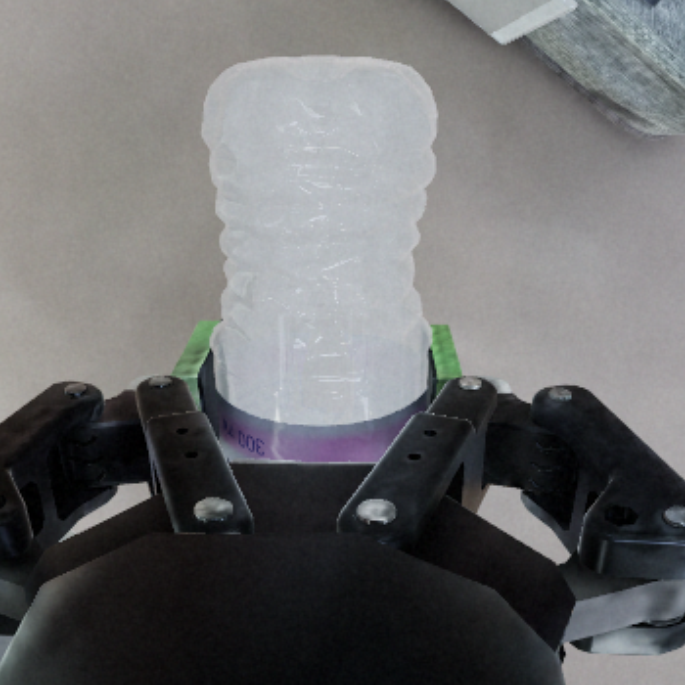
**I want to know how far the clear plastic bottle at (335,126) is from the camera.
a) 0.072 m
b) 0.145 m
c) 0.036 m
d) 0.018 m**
b

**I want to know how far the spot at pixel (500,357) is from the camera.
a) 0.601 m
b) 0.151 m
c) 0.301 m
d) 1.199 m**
c

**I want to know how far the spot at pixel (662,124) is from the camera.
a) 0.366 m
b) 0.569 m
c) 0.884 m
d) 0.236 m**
d

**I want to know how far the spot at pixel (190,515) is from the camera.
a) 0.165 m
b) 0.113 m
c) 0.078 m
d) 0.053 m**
b

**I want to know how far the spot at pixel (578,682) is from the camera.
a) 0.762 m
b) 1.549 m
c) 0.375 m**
c

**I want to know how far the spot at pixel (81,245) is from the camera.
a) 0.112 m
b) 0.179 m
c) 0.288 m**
c

